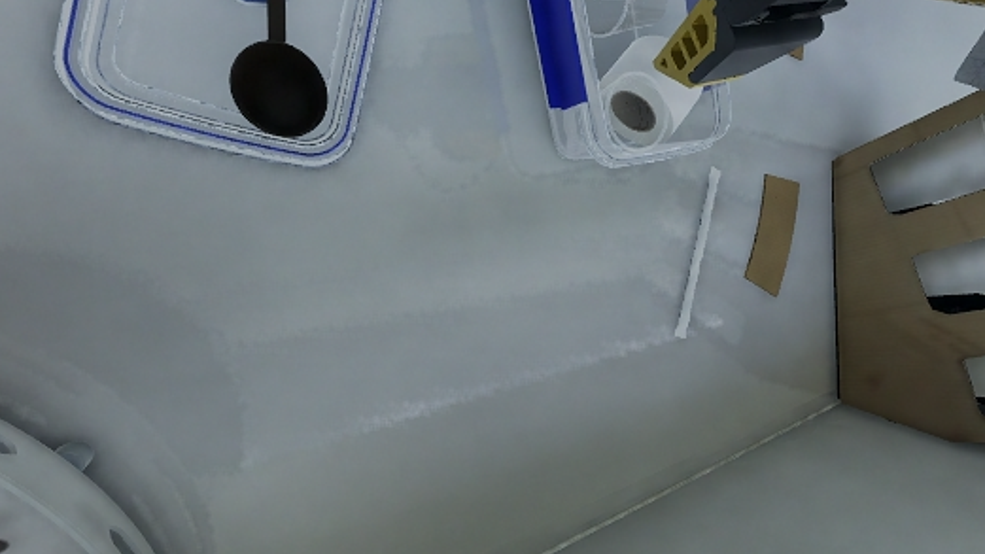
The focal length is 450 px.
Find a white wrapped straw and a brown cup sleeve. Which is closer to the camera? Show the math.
White wrapped straw: at (709, 193), depth ≈ 40.6 cm
Brown cup sleeve: at (766, 252), depth ≈ 45.3 cm
Comparison: 40.6 < 45.3
Answer: white wrapped straw
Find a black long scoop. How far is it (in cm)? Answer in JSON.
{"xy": [273, 65], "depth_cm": 22.7}
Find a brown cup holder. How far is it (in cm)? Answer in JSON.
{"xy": [912, 367], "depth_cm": 45.9}
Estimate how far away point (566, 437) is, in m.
0.347
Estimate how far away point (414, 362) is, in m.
0.288
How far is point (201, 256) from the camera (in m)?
0.232
